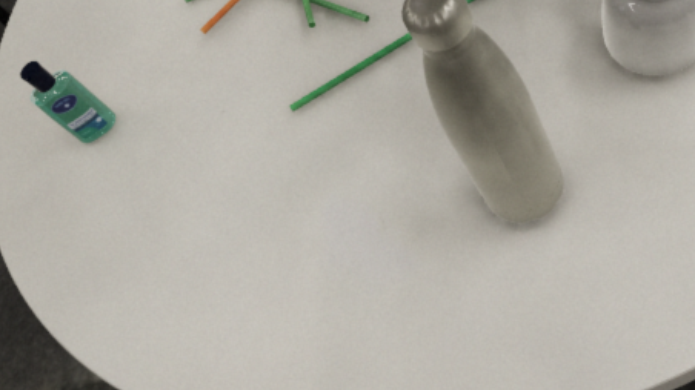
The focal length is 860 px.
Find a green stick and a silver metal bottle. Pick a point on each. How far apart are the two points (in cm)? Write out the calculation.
Green stick: at (329, 85), depth ≈ 88.6 cm
Silver metal bottle: at (523, 178), depth ≈ 66.5 cm
Gap in the image plane ≈ 19.4 cm
Depth gap = 88.6 − 66.5 = 22.1 cm
Straight-line distance = √(gap in the image plane² + depth gap²) = √(19.4² + 22.1²) = 29.4 cm
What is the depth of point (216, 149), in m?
0.91
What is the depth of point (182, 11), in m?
1.05
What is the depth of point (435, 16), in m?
0.54
